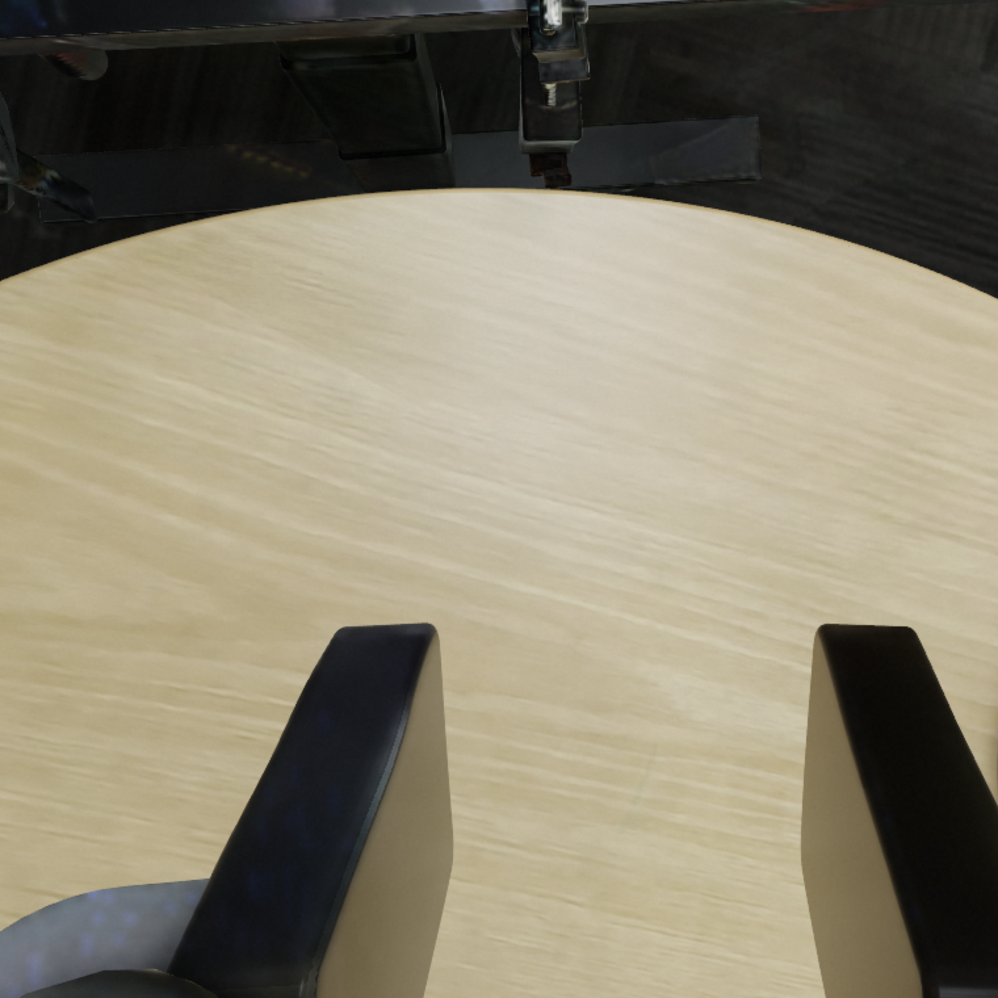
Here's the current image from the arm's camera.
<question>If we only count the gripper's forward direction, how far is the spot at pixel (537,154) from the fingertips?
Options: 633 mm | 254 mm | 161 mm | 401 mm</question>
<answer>401 mm</answer>
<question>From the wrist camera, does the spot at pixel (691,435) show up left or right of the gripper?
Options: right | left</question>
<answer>right</answer>
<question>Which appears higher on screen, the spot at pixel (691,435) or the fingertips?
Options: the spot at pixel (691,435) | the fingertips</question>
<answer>the spot at pixel (691,435)</answer>
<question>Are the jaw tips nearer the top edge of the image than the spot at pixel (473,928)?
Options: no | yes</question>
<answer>yes</answer>
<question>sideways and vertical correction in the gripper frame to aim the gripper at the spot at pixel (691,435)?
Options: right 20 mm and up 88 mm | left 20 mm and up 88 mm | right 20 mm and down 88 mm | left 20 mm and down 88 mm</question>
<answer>right 20 mm and down 88 mm</answer>
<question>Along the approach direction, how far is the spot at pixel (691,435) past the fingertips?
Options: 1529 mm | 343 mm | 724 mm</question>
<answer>343 mm</answer>
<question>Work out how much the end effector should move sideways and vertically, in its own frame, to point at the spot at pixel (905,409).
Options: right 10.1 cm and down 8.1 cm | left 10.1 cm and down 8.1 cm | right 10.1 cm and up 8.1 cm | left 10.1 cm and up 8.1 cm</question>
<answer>right 10.1 cm and down 8.1 cm</answer>
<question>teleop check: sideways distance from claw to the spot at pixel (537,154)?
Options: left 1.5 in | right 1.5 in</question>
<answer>left 1.5 in</answer>
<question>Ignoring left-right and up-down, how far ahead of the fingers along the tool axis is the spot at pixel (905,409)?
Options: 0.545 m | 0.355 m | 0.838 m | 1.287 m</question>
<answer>0.355 m</answer>
